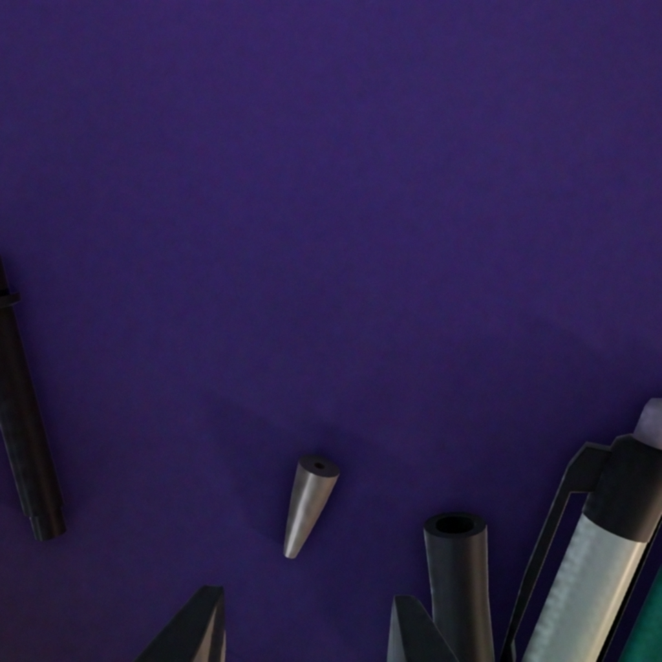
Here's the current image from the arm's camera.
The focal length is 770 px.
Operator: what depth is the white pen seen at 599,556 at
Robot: approx. 0.131 m
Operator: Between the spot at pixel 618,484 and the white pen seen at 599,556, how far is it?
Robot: approx. 0.013 m
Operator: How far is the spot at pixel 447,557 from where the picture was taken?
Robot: approx. 0.133 m
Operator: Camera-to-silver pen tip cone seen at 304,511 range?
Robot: approx. 0.136 m
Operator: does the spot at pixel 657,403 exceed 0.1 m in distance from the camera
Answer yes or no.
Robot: yes
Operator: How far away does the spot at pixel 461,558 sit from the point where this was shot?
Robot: approx. 0.132 m
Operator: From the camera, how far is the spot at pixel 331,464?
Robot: approx. 0.139 m
